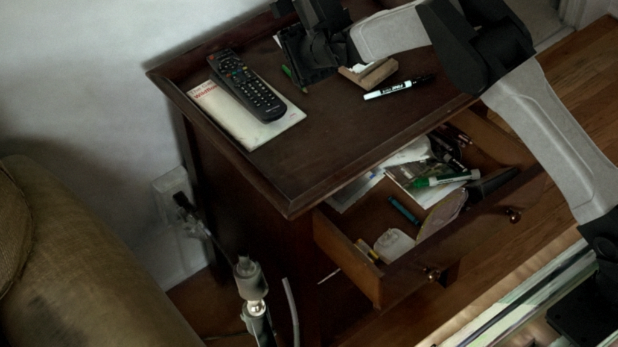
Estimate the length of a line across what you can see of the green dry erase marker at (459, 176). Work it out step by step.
True size ≈ 9.3 cm
Edge pixels: (429, 182), (480, 173)
Size in the image = √((480 − 429)² + (182 − 173)²) = 52 px
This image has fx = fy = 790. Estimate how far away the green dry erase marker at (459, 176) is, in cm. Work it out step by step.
Distance = focal length × true size ÷ size in the image = 790 × 9.3 ÷ 52 = 141.3 cm
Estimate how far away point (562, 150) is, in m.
0.903
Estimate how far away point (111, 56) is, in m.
1.405
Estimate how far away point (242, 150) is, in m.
1.327
